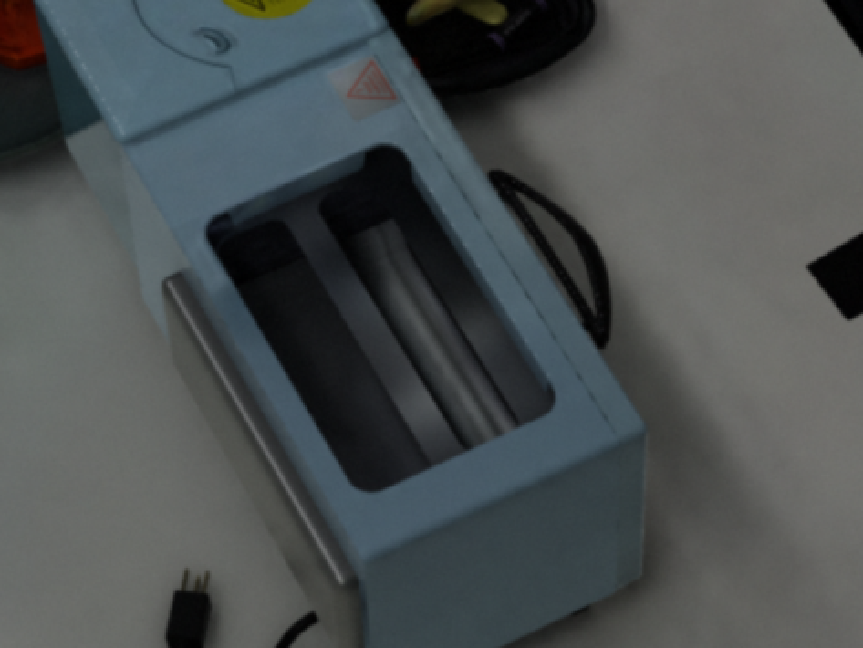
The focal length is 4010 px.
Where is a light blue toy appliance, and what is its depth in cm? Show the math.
Pixel: (221, 179)
Opposite edges: (173, 363), (525, 184)
Apparent size = √((525 − 173)² + (363 − 184)²) = 395 px
Real size ≈ 23.3 cm
Distance from the camera = focal length × real size ÷ apparent size = 4010 × 23.3 ÷ 395 = 236.5 cm
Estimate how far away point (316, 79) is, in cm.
236.0
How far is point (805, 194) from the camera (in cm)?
254.0
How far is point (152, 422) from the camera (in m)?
2.470
